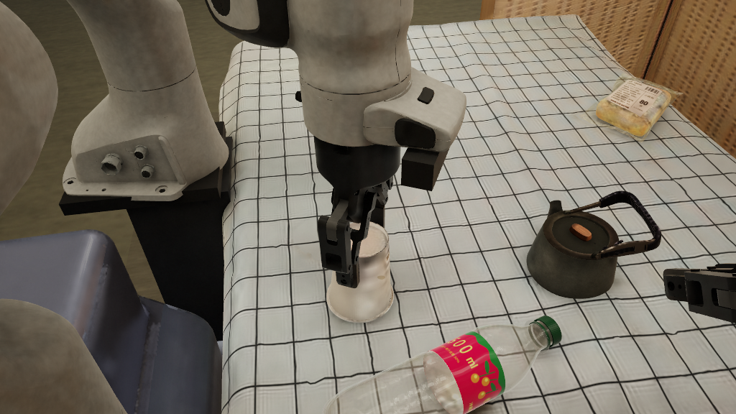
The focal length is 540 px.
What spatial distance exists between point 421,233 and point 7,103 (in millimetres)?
503

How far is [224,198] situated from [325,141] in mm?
361

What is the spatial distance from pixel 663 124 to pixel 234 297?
2.316ft

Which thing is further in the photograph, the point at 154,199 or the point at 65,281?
the point at 154,199

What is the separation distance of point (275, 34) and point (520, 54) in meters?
0.78

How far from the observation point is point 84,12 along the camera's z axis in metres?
0.57

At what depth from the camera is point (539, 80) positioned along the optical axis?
97.0 centimetres

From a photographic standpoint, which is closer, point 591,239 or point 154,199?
point 591,239

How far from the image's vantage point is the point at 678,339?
545 mm

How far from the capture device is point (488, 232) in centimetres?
66.9

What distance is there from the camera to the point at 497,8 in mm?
1378

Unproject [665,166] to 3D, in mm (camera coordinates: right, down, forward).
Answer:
(427, -58, 767)

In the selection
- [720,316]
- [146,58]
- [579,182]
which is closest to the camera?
[720,316]

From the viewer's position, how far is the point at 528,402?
496mm

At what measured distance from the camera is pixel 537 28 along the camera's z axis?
114.2 cm

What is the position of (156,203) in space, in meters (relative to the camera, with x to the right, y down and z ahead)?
(-0.284, -0.005, 0.718)

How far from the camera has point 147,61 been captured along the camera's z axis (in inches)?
24.54
